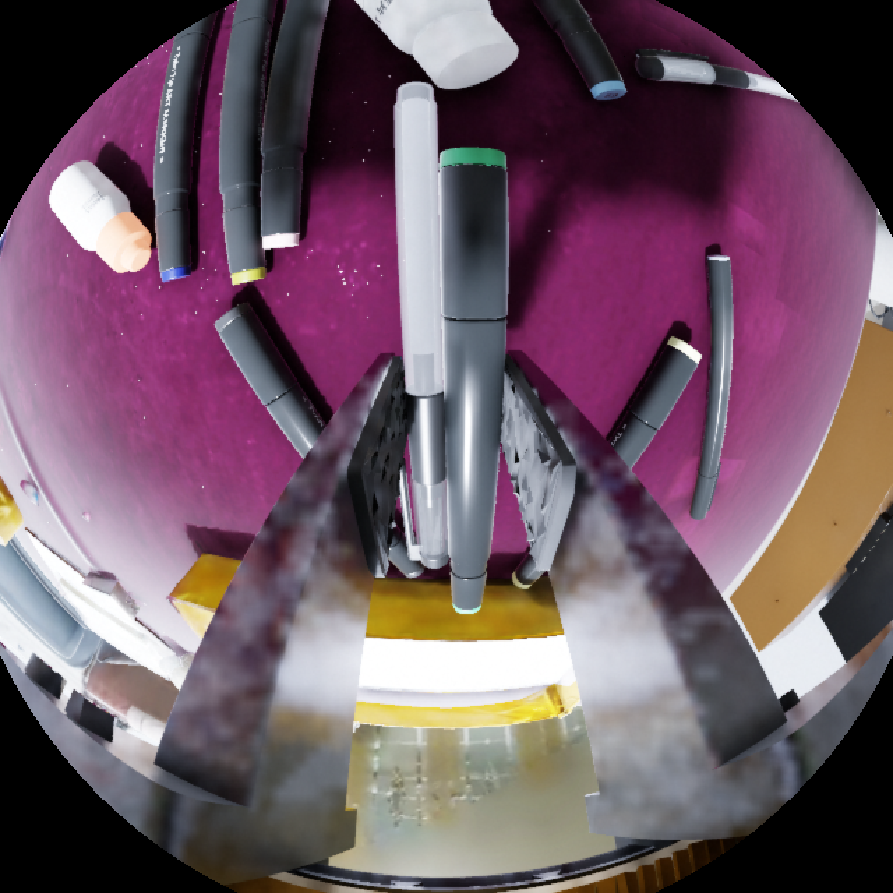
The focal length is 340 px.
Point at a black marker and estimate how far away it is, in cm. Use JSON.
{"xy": [483, 316], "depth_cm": 6.6}
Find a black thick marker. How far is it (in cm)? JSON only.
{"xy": [296, 409], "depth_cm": 11.6}
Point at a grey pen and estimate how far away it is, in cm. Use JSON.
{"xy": [417, 175], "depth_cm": 5.4}
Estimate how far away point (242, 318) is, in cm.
9.7
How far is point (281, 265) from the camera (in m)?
0.100
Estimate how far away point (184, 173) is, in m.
0.068
